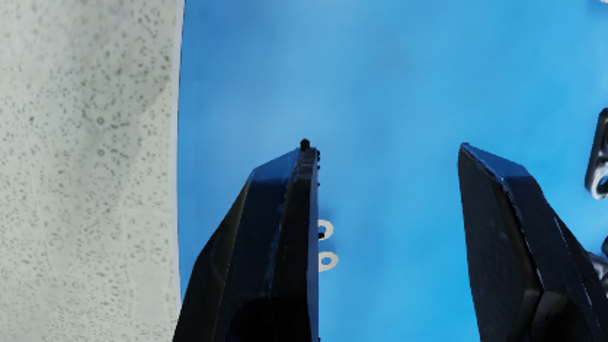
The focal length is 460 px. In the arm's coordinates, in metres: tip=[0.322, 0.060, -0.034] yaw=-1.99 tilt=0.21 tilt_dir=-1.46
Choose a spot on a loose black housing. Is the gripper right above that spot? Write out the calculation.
Loose black housing: at (605, 154)
Where the gripper would land: (348, 83)
Gap right in the image ≈ 0.112 m
Gap up in the image ≈ -0.032 m
Image right, in the arm's axes = (cos(yaw), sin(yaw)) = (cos(-1.99), sin(-1.99)) = (-0.407, -0.913)
Image up, in the arm's axes = (-sin(yaw), cos(yaw)) = (0.913, -0.407)
Move = gap right × image right + gap up × image up = 0.112 × (-0.407, -0.913) + (-0.032) × (0.913, -0.407) = (-0.075, -0.089) m
Target = tip + move = (0.322, 0.060) + (-0.075, -0.089) = (0.247, -0.029) m
Length of the move = √((-0.075)² + (-0.089)²) = 0.116 m
Lined up (within 0.02 m)? 0.116 ≥ 0.02, so no
